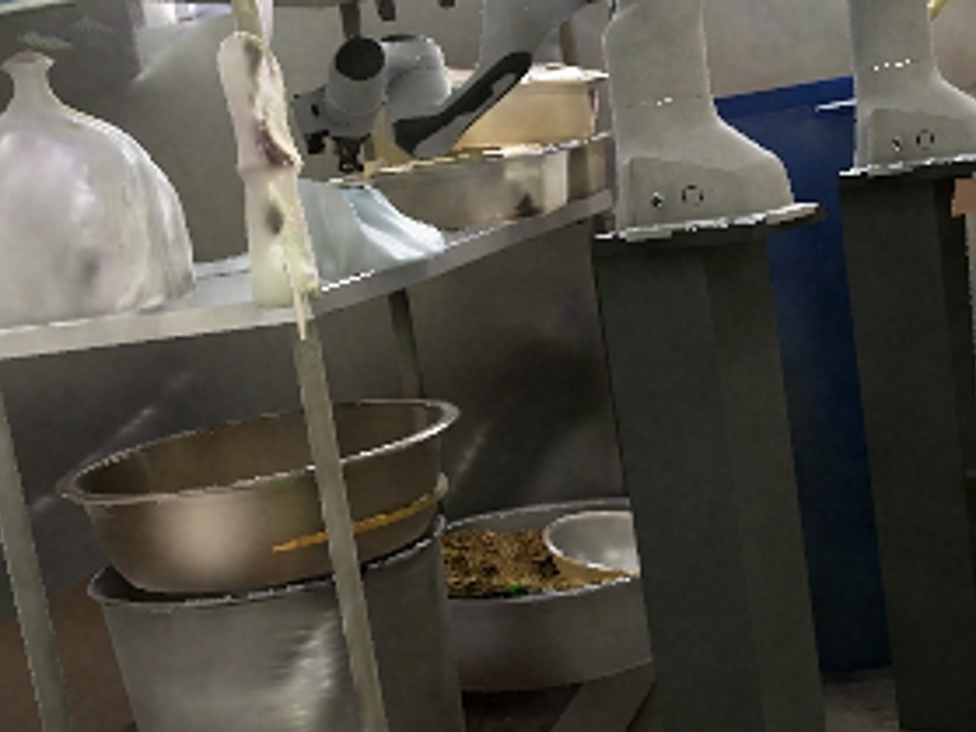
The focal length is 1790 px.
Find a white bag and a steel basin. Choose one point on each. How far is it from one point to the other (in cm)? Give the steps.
White bag: pixel (68, 183), depth ≈ 207.5 cm
Steel basin: pixel (264, 467), depth ≈ 259.7 cm
Difference in the image plane ≈ 34.8 cm
Depth difference = 259.7 - 207.5 = 52.2 cm
Total distance = √(difference in the image plane² + depth difference²) = √(34.8² + 52.2²) = 62.7 cm
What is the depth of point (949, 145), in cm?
238.4
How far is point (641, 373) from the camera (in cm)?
200.3
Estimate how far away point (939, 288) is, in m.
2.428
